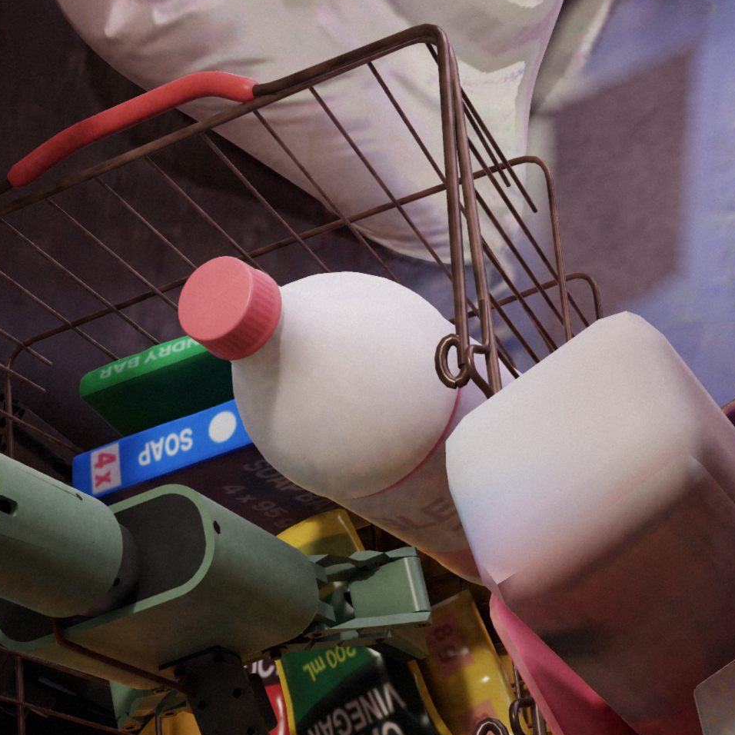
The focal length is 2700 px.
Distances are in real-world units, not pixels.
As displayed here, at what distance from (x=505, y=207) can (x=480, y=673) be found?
2.154ft

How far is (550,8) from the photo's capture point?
69.52 inches

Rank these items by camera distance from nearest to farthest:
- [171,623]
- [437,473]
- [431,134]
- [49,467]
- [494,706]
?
1. [171,623]
2. [437,473]
3. [494,706]
4. [49,467]
5. [431,134]

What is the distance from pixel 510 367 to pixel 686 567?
252 millimetres

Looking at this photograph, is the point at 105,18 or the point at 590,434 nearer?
the point at 590,434

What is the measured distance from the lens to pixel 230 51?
5.666ft

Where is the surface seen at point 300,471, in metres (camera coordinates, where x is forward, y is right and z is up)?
(1.074, -0.026, -0.041)

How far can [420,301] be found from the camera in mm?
1085

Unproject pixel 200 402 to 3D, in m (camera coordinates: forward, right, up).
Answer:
(1.239, -0.077, -0.016)

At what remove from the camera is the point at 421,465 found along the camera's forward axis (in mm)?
1081

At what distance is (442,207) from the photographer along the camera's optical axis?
1.774 metres

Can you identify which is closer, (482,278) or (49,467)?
(482,278)

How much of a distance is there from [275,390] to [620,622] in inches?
11.99

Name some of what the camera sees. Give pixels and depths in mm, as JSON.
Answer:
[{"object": "wire basket", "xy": [147, 108], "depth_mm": 1124}]

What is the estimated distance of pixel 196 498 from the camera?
1.004 m

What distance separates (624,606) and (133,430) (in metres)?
0.527

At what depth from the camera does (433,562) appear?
48.47 inches

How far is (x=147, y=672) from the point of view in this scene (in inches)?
41.35
